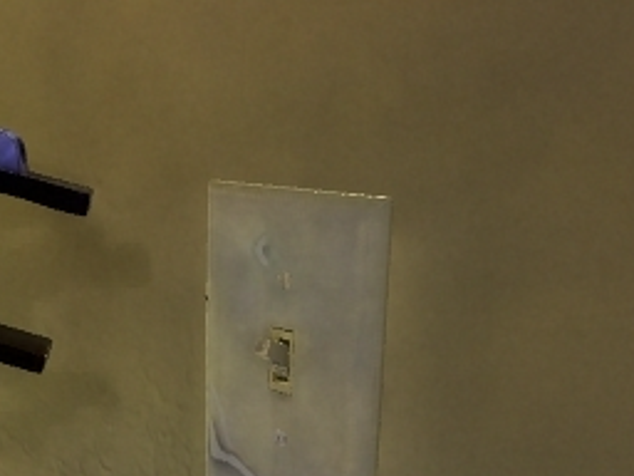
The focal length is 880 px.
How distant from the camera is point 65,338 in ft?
1.341

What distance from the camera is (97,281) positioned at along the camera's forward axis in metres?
0.389

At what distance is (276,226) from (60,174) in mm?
133

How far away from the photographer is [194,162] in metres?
0.345

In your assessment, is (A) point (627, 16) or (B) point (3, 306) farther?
(B) point (3, 306)

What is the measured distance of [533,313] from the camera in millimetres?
271

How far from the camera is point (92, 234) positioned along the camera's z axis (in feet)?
1.271

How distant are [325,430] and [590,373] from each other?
9.5 centimetres

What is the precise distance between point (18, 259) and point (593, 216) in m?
0.280

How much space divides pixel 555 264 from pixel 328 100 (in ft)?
0.309

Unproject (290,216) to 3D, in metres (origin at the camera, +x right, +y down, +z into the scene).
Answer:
(-0.010, -0.007, 0.312)

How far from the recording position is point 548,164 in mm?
264

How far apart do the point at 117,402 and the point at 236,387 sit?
0.083 meters

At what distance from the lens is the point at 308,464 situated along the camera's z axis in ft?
1.052

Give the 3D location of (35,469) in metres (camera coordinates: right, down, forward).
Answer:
(-0.147, 0.121, 0.437)

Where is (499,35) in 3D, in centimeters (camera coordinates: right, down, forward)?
(5.2, -5.8, 26.9)

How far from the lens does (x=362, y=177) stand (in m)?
0.301

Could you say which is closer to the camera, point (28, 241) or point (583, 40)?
point (583, 40)

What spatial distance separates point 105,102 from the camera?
0.372m

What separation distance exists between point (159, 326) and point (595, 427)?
0.182m
